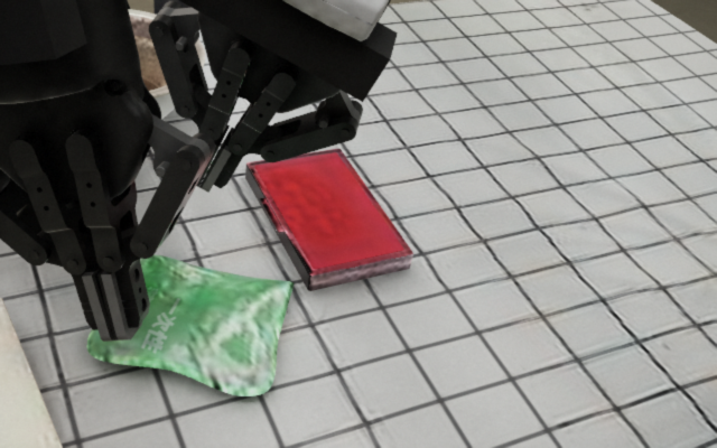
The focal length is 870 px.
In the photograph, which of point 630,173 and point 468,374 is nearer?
point 468,374

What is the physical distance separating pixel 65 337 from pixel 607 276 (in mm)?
349

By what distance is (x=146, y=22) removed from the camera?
26.45 inches

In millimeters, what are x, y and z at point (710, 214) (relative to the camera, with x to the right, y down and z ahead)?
(267, -7, 656)

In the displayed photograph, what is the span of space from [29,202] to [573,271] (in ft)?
1.147

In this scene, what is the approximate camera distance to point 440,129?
69.8 cm

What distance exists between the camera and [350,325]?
520 millimetres

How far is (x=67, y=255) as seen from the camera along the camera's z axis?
1.308ft

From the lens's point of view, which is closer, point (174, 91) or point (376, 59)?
point (376, 59)

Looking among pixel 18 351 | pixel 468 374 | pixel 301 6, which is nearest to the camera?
pixel 301 6

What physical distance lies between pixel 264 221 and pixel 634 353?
0.252 meters

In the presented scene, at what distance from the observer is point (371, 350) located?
1.662 ft

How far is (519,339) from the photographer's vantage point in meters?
0.529

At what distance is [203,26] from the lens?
449 mm

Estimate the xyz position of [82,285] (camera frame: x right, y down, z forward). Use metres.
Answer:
(-0.131, 0.029, 0.410)

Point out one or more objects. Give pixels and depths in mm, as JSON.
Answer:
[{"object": "red flat case", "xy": [341, 206], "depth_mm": 582}]

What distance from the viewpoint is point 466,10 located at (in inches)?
34.33

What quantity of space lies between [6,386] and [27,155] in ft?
0.381
